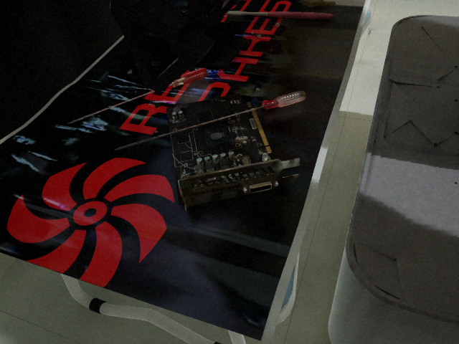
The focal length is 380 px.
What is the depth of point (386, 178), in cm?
38.5
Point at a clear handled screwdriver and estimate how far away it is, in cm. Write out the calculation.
Position in the image: (279, 103)
Edge pixels: (116, 148), (305, 94)
Size in the image = √((305 − 116)² + (148 − 94)²) = 197 px
Physical size ≈ 24.5 cm
Distance = focal length × physical size ÷ size in the image = 380 × 24.5 ÷ 197 = 47.3 cm
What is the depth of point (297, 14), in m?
0.638
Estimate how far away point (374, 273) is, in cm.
31.8
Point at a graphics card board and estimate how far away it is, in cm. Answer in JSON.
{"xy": [206, 179], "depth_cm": 37.1}
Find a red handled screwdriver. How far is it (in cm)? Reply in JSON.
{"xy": [191, 78], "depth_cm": 54.2}
